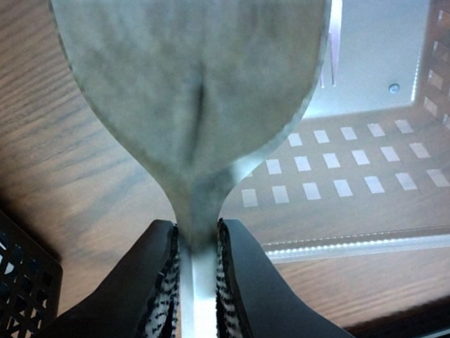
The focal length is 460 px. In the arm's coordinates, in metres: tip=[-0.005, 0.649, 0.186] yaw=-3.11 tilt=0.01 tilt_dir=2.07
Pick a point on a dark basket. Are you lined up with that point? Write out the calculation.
Dark basket: pixel (38, 271)
Going straight down, the gripper lands at: (196, 72)
Offset right in the picture ≈ -0.093 m
Offset up in the picture ≈ -0.132 m
Picture right, in the arm's axes = (cos(yaw), sin(yaw)) = (cos(-3.11), sin(-3.11)) = (-1.000, -0.032)
Picture up, in the arm's axes = (-sin(yaw), cos(yaw)) = (0.032, -1.000)
Move = offset right × picture right + offset up × picture up = -0.093 × (-1.000, -0.032) + (-0.132) × (0.032, -1.000) = (0.089, 0.135) m
Target = tip + move = (-0.005, 0.649) + (0.089, 0.135) = (0.084, 0.784) m
Length of the move = √(0.089² + 0.135²) = 0.162 m
Lined up (within 0.02 m)? 0.162 ≥ 0.02, so no
